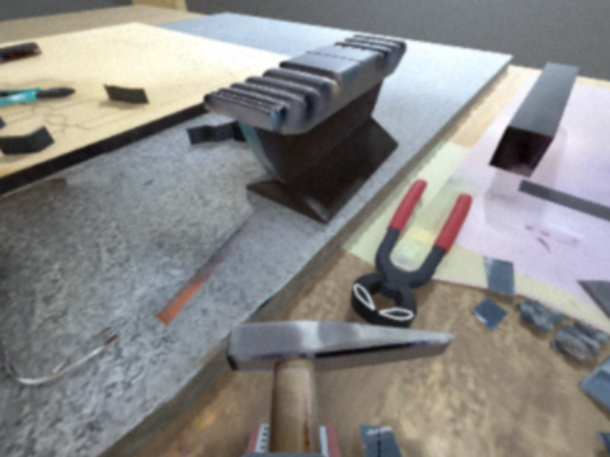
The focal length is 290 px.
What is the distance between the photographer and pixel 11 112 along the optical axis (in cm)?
44.7

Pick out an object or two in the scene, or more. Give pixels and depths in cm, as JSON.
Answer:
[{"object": "hammer", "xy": [308, 347], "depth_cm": 16.8}, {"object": "saw blade", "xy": [174, 309], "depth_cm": 22.6}, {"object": "red handled cutter", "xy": [369, 285], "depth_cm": 25.1}, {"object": "long black block", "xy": [544, 118], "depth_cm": 33.2}, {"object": "bent metal strip", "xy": [32, 142], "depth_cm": 35.1}, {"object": "dark metal anvil", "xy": [287, 121], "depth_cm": 21.0}]

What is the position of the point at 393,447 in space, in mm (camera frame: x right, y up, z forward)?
(56, -138, 191)

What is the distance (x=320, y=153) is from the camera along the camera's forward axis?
315 mm

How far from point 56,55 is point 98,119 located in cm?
45.0

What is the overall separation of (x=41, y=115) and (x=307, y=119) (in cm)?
45.5

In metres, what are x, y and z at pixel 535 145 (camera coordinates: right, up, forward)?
(0.250, 0.090, 0.314)

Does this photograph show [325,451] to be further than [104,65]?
No

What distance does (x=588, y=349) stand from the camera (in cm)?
22.7

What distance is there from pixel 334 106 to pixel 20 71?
720 millimetres

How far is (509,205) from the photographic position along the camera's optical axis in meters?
0.350

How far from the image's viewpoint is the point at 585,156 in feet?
1.406

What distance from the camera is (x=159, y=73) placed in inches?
22.72

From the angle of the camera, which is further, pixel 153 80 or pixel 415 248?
pixel 153 80

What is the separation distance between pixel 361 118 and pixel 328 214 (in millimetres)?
156

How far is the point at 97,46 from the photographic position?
2.415 feet

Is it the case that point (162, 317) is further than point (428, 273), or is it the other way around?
point (428, 273)

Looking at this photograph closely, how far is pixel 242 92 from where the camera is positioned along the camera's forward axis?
8.60 inches
